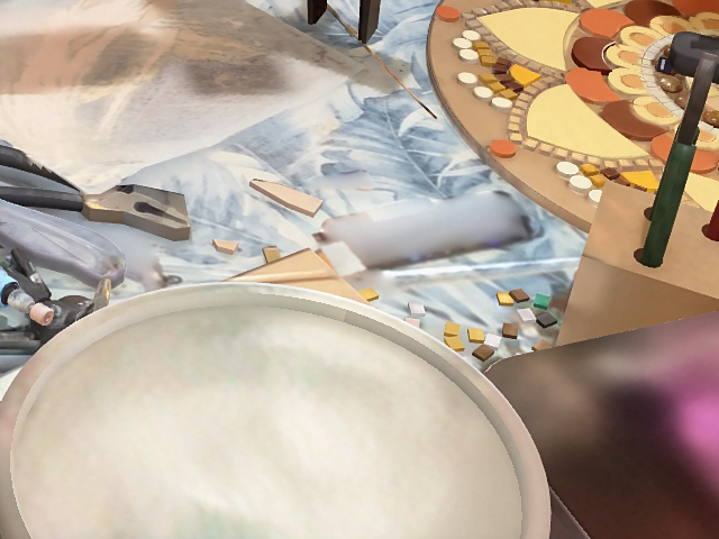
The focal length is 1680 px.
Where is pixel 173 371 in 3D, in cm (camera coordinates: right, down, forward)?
(-8.0, 4.4, 72.7)

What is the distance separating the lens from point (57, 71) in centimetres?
116.5

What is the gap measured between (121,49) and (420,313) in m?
0.336

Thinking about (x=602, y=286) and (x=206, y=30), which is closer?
(x=602, y=286)

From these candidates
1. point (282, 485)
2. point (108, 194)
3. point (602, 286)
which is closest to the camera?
point (282, 485)

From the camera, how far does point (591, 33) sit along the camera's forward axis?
4.274 feet

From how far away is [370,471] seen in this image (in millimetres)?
697

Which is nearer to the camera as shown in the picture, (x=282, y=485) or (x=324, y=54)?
(x=282, y=485)

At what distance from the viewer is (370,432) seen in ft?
2.346

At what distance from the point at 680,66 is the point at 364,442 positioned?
636mm

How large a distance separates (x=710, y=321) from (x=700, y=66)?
0.470 feet

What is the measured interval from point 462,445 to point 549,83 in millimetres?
562

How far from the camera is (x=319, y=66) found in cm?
122.0

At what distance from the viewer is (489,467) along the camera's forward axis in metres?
0.709

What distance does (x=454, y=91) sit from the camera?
120.7 centimetres

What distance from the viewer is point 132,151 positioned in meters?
1.087

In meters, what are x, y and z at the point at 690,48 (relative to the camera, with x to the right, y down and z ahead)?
(0.247, -0.165, 1.258)
